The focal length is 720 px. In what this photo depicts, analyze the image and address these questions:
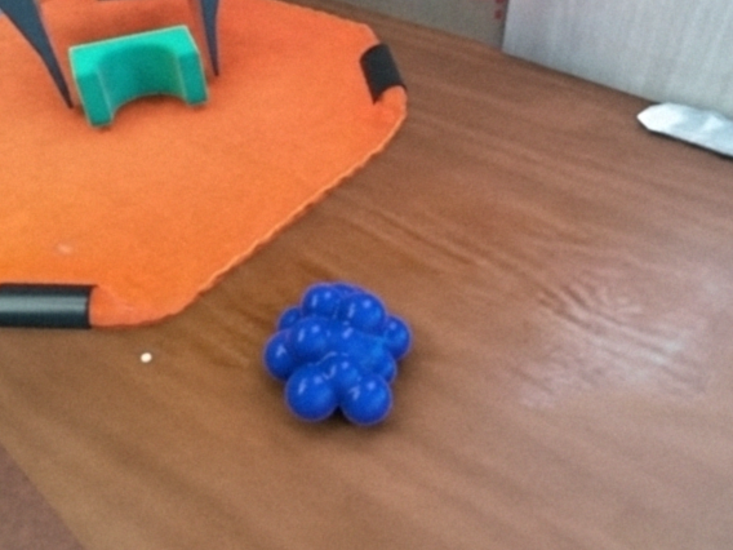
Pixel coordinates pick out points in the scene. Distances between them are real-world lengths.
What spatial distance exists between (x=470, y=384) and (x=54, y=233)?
0.187 meters

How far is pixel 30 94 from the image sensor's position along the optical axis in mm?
391

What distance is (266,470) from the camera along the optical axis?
224 millimetres

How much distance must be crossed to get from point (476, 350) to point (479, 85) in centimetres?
18.7

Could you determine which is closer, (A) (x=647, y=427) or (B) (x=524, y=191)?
(A) (x=647, y=427)

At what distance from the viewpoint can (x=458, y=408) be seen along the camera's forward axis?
238 mm

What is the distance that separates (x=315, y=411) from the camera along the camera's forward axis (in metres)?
0.224

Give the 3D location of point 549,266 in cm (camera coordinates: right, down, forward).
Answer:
(7.3, -0.3, 28.6)

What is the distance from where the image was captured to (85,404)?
24.3cm

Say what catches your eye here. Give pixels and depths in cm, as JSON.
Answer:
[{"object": "blue toy grapes", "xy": [349, 336], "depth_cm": 23.2}, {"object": "white strip", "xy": [676, 122], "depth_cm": 34.9}]

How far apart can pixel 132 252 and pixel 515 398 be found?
164mm

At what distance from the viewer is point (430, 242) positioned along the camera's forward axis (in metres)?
0.298

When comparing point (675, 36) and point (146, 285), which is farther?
point (675, 36)

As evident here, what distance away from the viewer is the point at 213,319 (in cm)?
27.0

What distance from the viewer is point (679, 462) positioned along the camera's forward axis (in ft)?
0.728

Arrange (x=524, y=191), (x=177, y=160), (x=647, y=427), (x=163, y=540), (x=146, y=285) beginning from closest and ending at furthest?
(x=163, y=540) → (x=647, y=427) → (x=146, y=285) → (x=524, y=191) → (x=177, y=160)

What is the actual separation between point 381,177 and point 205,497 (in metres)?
0.170

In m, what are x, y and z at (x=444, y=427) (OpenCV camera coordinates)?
(0.025, 0.049, 0.233)
